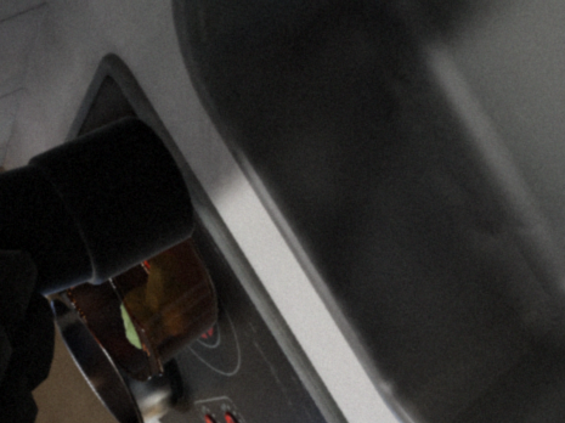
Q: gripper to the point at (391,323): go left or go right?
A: Right.
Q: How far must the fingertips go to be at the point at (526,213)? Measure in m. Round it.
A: 0.21 m.
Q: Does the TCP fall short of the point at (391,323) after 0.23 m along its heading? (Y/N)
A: N.
